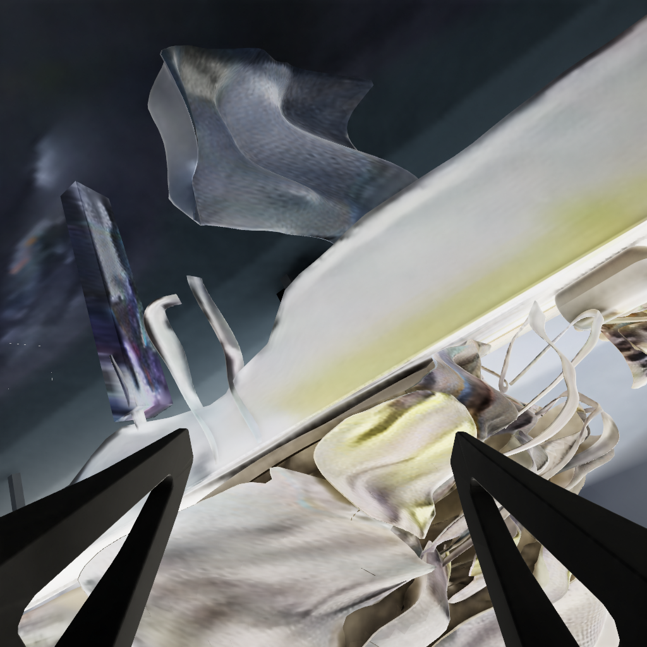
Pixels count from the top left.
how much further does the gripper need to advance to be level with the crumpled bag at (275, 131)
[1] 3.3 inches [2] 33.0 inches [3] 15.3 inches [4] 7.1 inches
[3]
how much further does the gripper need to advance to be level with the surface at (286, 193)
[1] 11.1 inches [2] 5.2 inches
[1]
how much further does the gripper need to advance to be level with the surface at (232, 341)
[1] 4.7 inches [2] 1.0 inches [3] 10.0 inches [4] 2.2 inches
[3]
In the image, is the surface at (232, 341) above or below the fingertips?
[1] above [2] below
[1]
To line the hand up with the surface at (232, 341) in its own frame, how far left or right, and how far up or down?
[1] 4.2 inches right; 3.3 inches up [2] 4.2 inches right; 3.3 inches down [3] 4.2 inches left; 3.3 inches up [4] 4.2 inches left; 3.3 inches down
[4]
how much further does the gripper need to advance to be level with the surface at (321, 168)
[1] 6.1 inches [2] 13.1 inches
[2]
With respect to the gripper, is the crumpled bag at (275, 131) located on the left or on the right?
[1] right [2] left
[2]
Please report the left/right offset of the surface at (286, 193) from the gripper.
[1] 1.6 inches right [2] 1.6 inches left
[2]
